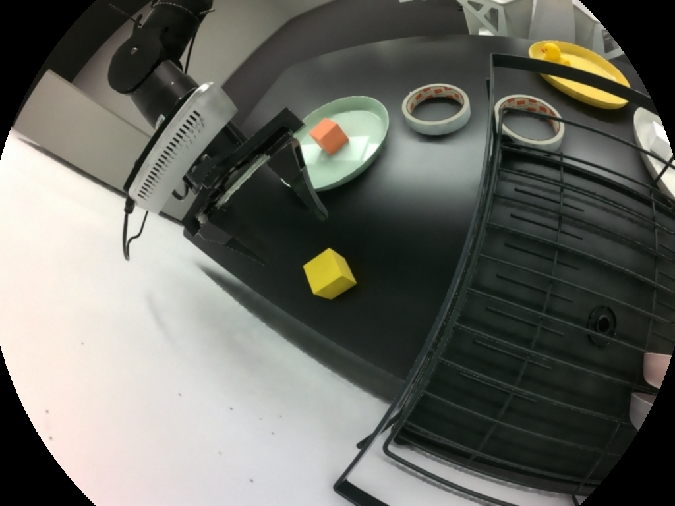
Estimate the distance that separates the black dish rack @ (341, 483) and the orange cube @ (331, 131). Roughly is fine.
Roughly 35 cm.

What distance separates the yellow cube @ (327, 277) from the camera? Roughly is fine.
Roughly 23 cm.

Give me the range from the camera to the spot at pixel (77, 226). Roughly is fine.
Roughly 23 cm.

